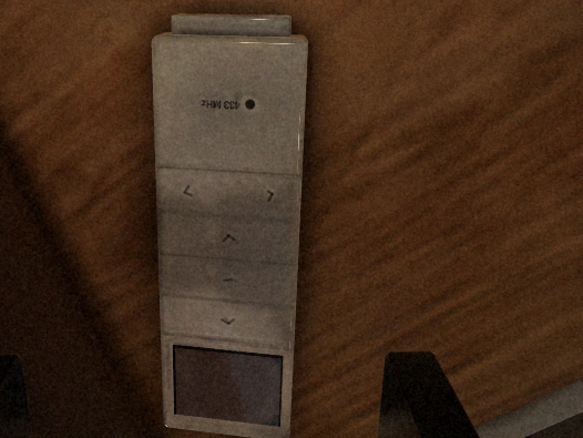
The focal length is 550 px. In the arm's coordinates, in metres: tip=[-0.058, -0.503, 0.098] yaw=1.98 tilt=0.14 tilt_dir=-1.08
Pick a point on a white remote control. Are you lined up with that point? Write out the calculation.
White remote control: pixel (244, 383)
Spot straight below the gripper: (251, 222)
Gap right in the image: about -0.002 m
Gap up in the image: about -0.055 m
Image right, in the arm's axes = (cos(yaw), sin(yaw)) = (cos(1.98), sin(1.98)) = (-0.398, 0.917)
Image up, in the arm's axes = (-sin(yaw), cos(yaw)) = (-0.917, -0.398)
Move = gap right * image right + gap up * image up = -0.002 * (-0.398, 0.917) + (-0.055) * (-0.917, -0.398) = (0.051, 0.020) m
Target = tip + move = (-0.058, -0.503) + (0.051, 0.020) = (-0.007, -0.483) m
Distance to move = sqrt(0.051^2 + 0.020^2) = 0.055 m
Lined up (within 0.02 m)? 0.055 >= 0.02, so no
